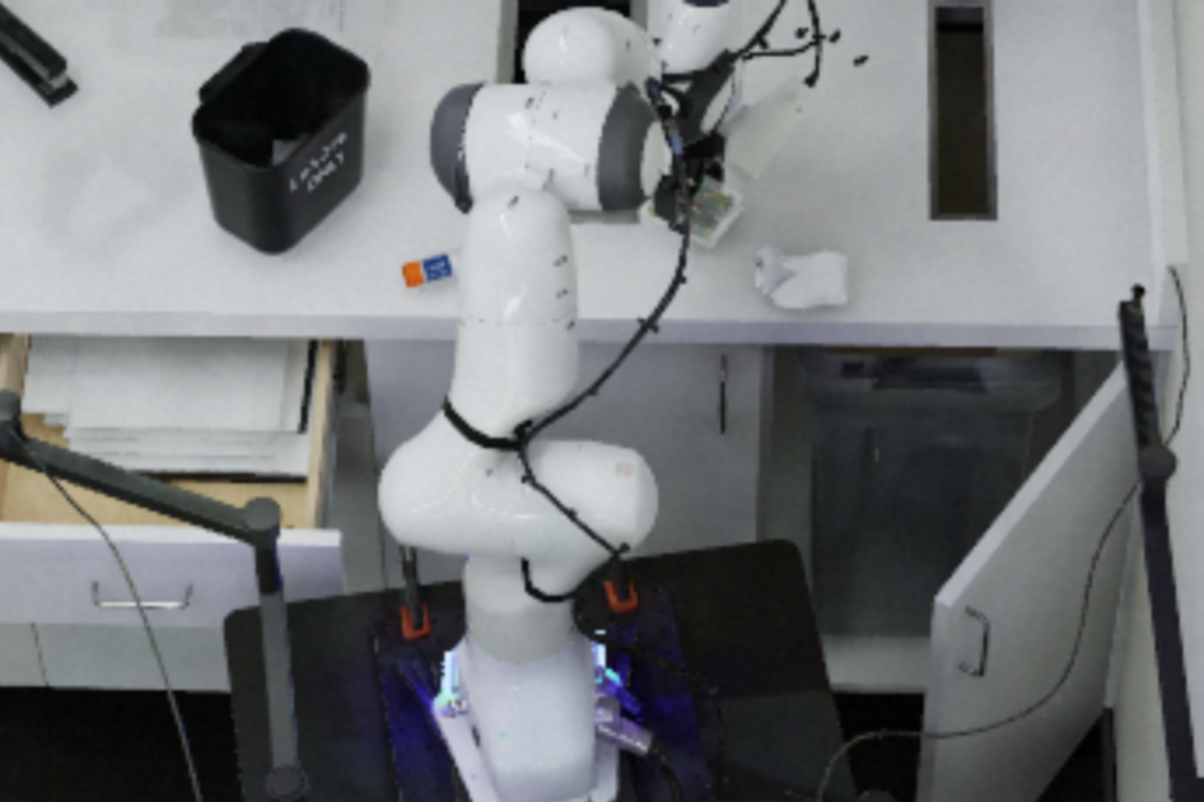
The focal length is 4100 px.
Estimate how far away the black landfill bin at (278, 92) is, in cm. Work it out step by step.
True size ~ 24.2 cm
Opposite edges: (270, 255), (284, 28)
Size in pixels = sqrt((284 - 270)**2 + (255 - 28)**2) = 227 px
Depth = focal length * true size / size in pixels = 4100 * 24.2 / 227 = 437.1 cm
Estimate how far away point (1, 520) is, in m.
4.415
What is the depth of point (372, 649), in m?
4.182
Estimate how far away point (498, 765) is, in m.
3.948
